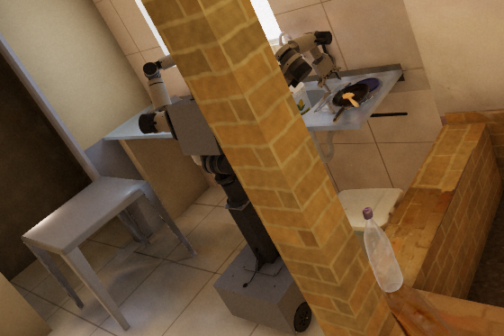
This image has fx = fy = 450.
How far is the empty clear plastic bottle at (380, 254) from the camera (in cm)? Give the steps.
Actual span ≈ 9.0 cm
Opposite edges: (369, 259), (393, 250)
Apparent span = √((393 - 369)² + (259 - 250)²) = 26 px
Depth = focal length × actual span / apparent span = 450 × 9.0 / 26 = 155.8 cm
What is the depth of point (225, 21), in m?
1.046
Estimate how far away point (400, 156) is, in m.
2.739
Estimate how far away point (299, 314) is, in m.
2.294
